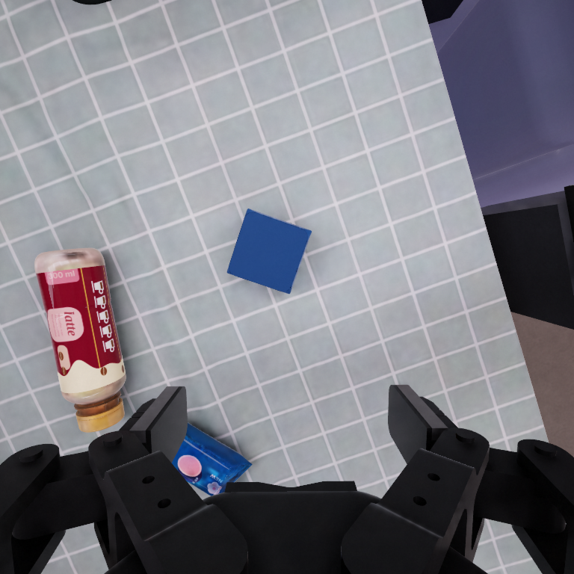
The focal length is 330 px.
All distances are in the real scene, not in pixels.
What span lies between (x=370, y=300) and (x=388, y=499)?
296mm

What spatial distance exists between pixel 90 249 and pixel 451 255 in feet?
1.164

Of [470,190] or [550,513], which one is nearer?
[550,513]

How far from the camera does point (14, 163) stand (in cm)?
33.0

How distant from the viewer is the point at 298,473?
1.231 ft

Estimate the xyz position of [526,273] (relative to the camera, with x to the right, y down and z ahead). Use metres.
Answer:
(0.299, -0.017, 0.419)

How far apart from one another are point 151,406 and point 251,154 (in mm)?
275

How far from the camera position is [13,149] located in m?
0.328

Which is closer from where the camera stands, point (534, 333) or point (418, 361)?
point (418, 361)

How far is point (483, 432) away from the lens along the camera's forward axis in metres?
0.372

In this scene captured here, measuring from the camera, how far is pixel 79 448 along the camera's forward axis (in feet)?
1.204

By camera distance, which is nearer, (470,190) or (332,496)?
(332,496)

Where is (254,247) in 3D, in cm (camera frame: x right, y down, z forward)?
(-2.8, -3.3, 28.3)

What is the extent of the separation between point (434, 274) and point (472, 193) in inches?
3.54

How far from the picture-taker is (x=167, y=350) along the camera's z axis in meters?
0.353

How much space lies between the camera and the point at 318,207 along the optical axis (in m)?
0.340

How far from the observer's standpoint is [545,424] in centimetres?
117.4
